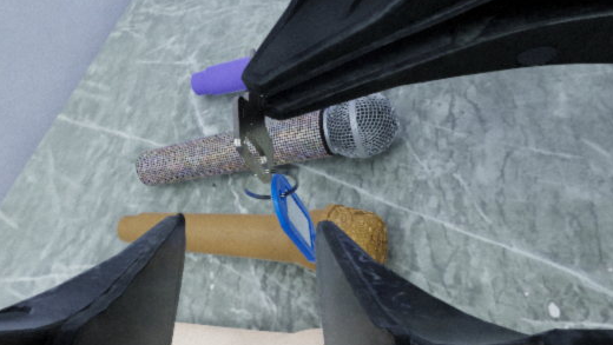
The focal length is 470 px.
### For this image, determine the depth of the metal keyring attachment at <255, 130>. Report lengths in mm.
143 mm.

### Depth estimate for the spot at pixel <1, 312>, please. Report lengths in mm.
72 mm.

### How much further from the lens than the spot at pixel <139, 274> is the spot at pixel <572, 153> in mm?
230 mm.

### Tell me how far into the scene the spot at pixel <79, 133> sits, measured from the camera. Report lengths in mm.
559 mm.

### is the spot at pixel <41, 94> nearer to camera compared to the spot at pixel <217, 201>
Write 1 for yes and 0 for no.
0

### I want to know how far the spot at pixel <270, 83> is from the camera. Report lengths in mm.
143 mm.

